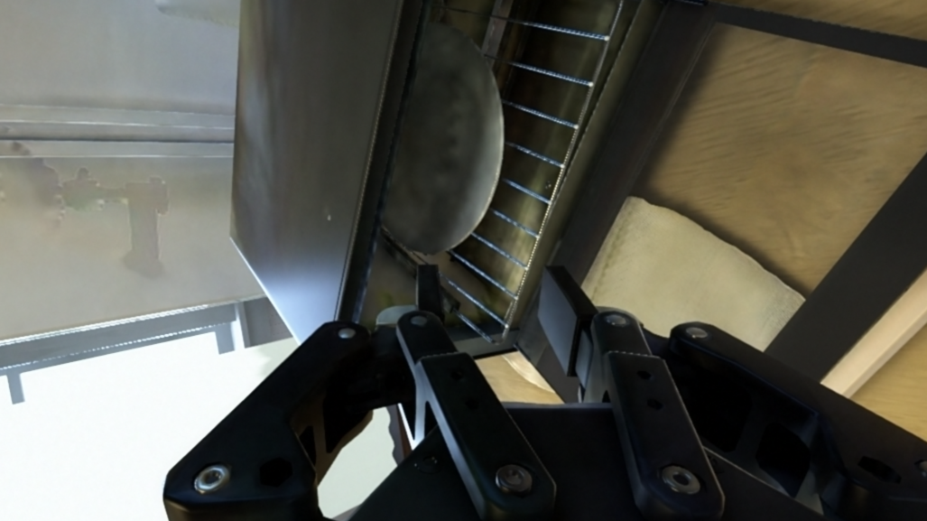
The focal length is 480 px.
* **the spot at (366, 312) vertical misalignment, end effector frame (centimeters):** 10.2 down
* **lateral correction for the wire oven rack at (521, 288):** right
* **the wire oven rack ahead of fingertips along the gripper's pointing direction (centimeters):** 14.6
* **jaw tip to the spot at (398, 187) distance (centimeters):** 26.6
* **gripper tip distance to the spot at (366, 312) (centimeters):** 20.7
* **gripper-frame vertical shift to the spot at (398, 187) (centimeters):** 2.8 down
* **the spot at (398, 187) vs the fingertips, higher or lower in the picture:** higher
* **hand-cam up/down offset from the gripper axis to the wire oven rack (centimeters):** 7.2 down
